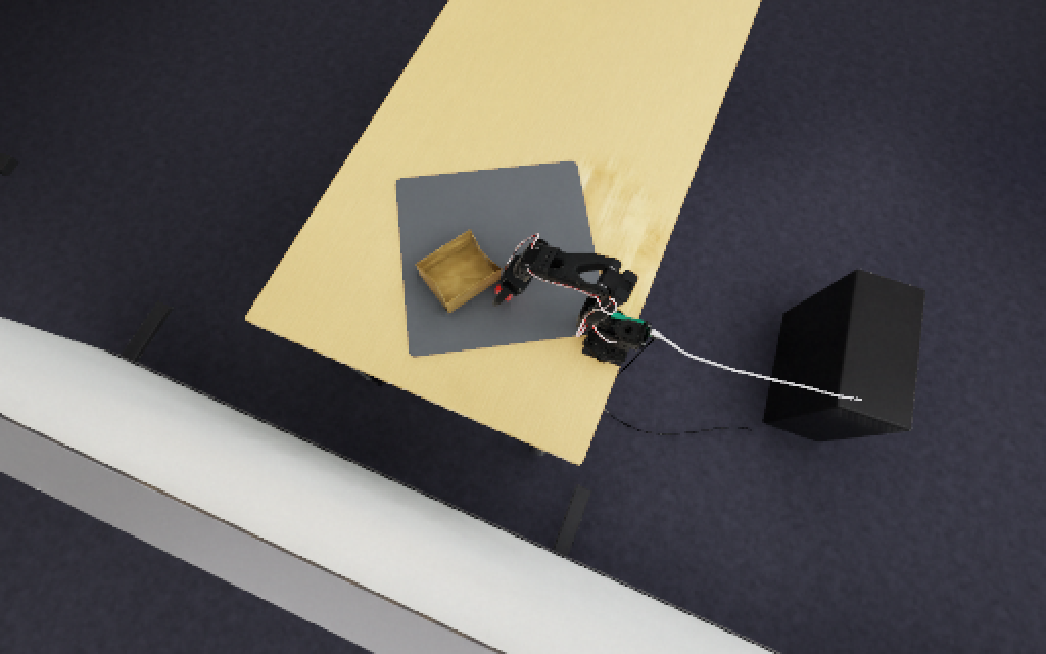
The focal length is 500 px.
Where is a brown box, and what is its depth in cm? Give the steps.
Pixel: (446, 274)
Edges: (443, 245), (475, 293)
Span in pixels = sqrt((475 - 443)^2 + (293 - 245)^2) = 58 px
Physical span ≈ 11.6 cm
Depth = focal length * physical span / span in pixels = 500 * 11.6 / 58 = 100.0 cm
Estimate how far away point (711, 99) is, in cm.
115.5
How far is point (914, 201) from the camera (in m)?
1.964
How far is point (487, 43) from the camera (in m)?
1.179
